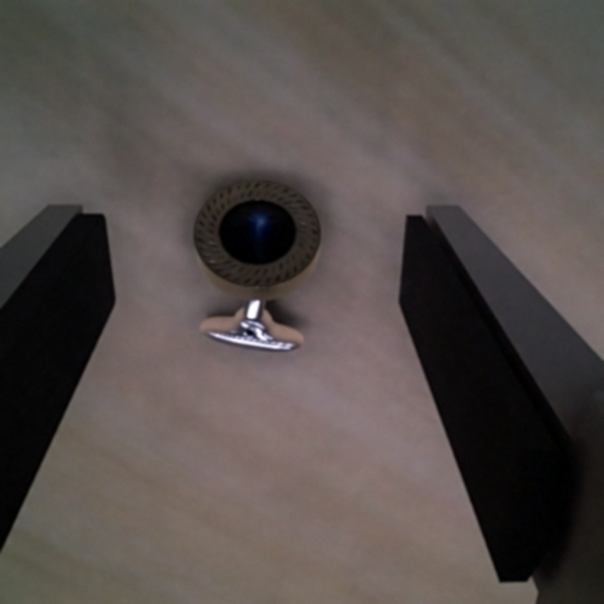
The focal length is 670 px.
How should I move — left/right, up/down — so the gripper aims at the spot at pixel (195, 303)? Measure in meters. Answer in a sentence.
Aiming the tool tip at the spot at pixel (195, 303) without moving forward requires 0.011 meters to the left and 0.016 meters down.
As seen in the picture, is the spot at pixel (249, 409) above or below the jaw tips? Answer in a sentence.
The spot at pixel (249, 409) appears below the jaw tips in the picture.
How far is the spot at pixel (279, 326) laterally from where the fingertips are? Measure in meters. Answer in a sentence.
The side offset from the fingertips to the spot at pixel (279, 326) works out to 0.003 meters to the right.
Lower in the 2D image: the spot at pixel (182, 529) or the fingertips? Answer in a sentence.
In the 2D image, the spot at pixel (182, 529) appears lower than the fingertips.
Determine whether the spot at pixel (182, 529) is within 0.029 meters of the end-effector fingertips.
no
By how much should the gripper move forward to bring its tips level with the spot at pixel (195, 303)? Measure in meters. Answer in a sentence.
Projected onto the approach axis, the distance from the fingertips to the spot at pixel (195, 303) comes to 0.020 meters.
